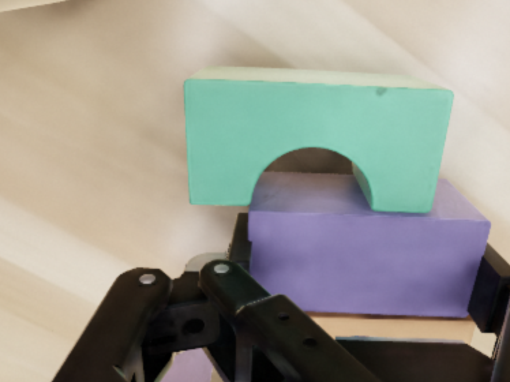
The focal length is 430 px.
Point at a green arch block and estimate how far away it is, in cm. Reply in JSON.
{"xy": [382, 148], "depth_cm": 12.4}
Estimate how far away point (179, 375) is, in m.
0.187
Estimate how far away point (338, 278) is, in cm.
14.0
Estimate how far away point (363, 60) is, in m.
0.150
